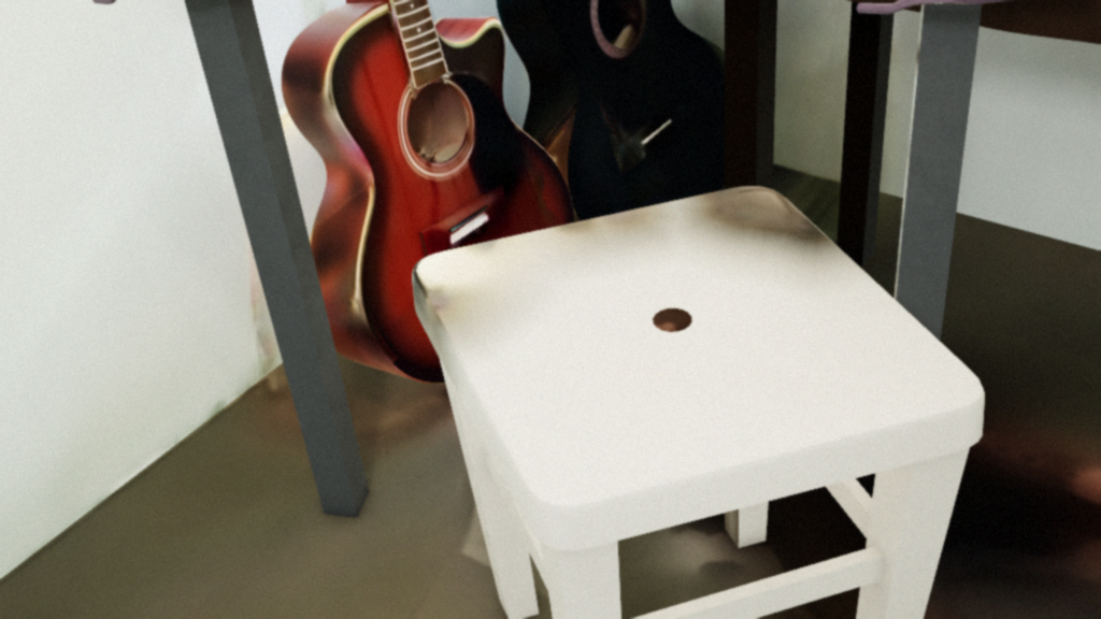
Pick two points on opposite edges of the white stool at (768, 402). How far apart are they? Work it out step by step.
True size ≈ 40.2 cm
Edges: (450, 402), (984, 402)
Apparent size = 984 - 450 = 534 px
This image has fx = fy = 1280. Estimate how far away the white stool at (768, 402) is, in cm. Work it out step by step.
Depth = focal length * true size / apparent size = 1280 * 40.2 / 534 = 96.4 cm
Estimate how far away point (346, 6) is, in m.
1.479
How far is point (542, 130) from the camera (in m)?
1.742
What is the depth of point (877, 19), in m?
1.579
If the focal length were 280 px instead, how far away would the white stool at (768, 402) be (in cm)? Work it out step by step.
Depth = focal length * true size / apparent size = 280 * 40.2 / 534 = 21.1 cm
